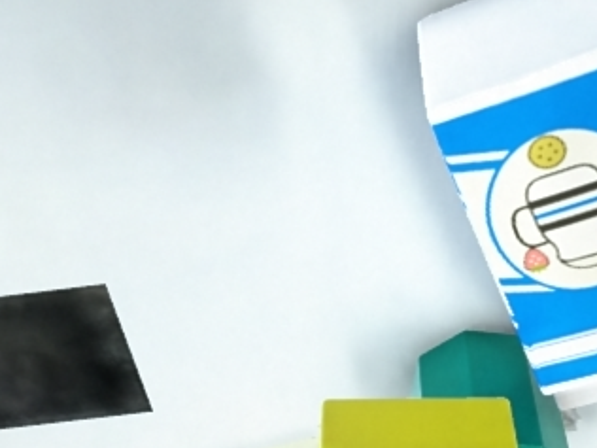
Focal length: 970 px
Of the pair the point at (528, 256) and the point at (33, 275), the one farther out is the point at (33, 275).
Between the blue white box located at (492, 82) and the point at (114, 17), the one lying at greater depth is the point at (114, 17).
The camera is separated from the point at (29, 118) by 226 mm.
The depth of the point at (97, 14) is 210 mm.
